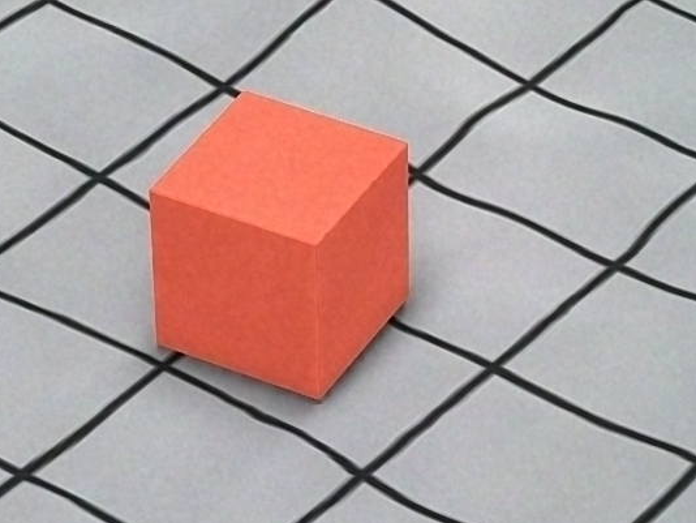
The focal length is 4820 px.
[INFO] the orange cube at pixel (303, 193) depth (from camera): 882 millimeters
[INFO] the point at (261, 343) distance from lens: 892 millimeters
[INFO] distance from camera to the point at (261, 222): 876 millimeters
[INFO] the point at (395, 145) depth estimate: 894 millimeters
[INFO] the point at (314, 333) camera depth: 883 millimeters
